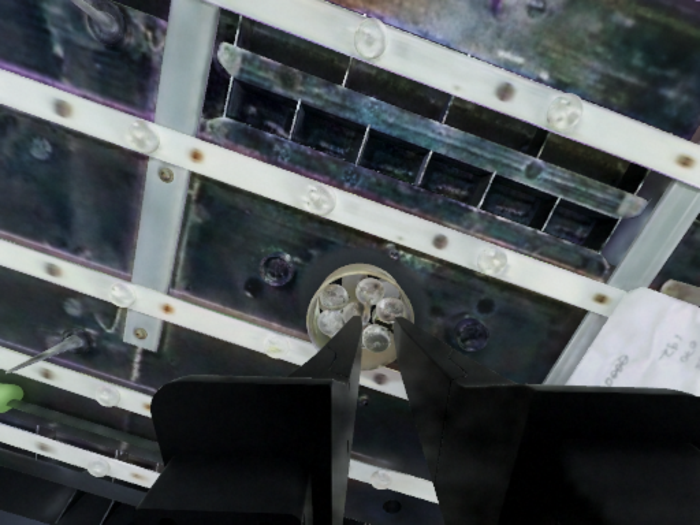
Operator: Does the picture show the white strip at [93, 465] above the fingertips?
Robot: No.
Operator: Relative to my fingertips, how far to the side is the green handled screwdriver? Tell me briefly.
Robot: Around 9.6 inches to the left.
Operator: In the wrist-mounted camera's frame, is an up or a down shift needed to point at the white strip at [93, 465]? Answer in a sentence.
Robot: The gripper should go down.
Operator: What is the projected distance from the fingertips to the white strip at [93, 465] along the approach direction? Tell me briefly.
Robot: Around 0.7 inches to go.
